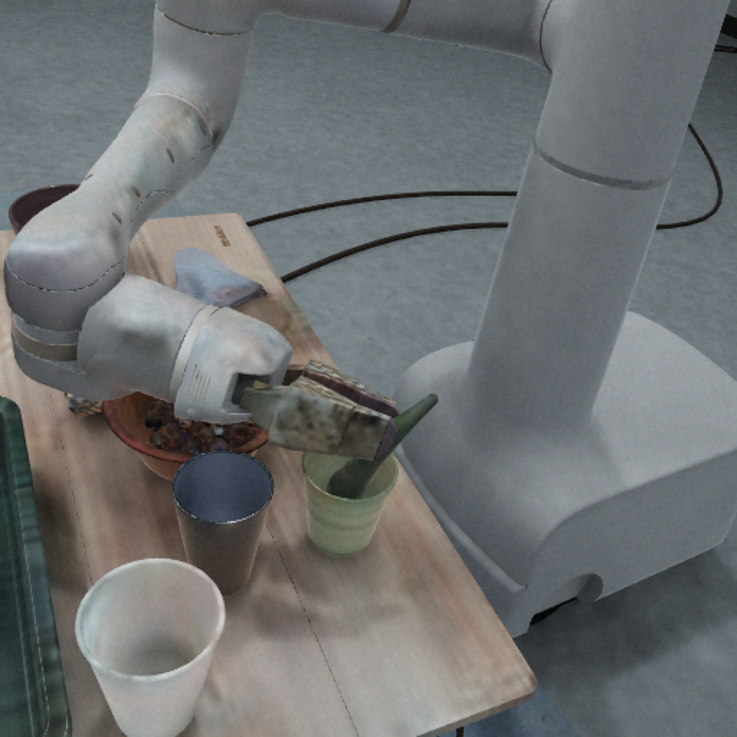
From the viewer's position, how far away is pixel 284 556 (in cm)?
68.1

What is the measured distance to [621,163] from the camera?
808 mm

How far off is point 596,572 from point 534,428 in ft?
0.816

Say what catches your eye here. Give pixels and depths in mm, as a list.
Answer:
- white round container (140,645): 562 mm
- dark cup (216,533): 573 mm
- green long vegetable (351,482): 629 mm

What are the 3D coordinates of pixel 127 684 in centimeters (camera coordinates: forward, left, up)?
(47.0, 14.2, -18.7)

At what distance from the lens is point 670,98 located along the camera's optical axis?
0.771m

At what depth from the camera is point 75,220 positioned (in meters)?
0.587

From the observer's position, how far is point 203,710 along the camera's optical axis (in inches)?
22.22

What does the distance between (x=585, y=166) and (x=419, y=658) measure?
1.680 ft

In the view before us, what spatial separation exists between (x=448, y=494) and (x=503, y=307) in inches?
11.33

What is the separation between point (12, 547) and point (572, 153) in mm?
645

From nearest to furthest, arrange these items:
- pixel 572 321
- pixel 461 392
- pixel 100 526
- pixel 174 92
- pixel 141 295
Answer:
pixel 141 295 < pixel 100 526 < pixel 174 92 < pixel 572 321 < pixel 461 392

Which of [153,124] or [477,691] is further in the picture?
[153,124]

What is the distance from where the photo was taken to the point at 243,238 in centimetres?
110.5

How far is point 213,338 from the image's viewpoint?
0.576 m

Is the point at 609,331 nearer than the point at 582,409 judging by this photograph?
Yes

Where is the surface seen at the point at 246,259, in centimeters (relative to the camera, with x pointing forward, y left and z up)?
(106.0, 16.2, 14.5)

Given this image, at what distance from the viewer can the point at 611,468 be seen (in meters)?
1.044
